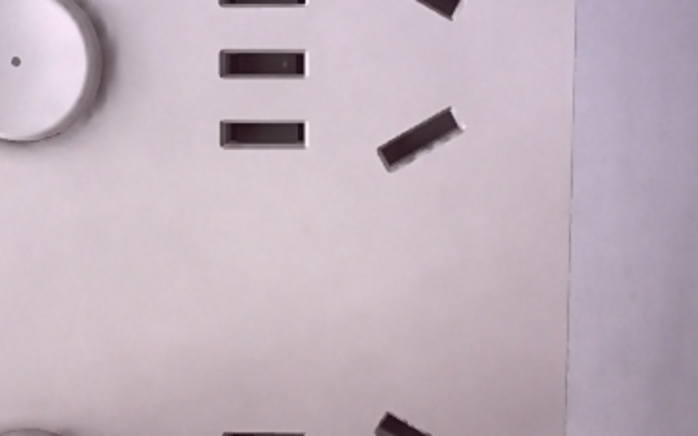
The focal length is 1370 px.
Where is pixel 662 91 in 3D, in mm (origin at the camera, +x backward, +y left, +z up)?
(-275, -62, 25)

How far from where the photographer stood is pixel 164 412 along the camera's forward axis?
128 mm

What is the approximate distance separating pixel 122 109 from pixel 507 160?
3.5 cm

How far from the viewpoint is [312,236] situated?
12.6 centimetres

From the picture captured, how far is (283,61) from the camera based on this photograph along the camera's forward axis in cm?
12.9

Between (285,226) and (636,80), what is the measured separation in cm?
17.1

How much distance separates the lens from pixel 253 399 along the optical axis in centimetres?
12.8

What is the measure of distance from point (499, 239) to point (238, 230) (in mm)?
24

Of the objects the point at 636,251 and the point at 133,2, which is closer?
the point at 133,2

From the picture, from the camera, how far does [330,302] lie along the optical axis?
0.416 feet

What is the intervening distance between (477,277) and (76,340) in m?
0.04

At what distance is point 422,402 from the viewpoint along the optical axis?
5.03 inches

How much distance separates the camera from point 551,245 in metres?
0.13

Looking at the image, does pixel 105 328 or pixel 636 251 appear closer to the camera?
pixel 105 328

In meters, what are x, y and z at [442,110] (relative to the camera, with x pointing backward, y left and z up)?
(-0.125, -0.008, 0.010)

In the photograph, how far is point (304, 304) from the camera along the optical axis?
0.13 metres

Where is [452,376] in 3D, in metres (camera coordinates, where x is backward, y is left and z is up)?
(-0.127, -0.010, -0.015)

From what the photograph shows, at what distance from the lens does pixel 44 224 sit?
126 millimetres

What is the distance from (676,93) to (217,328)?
167mm
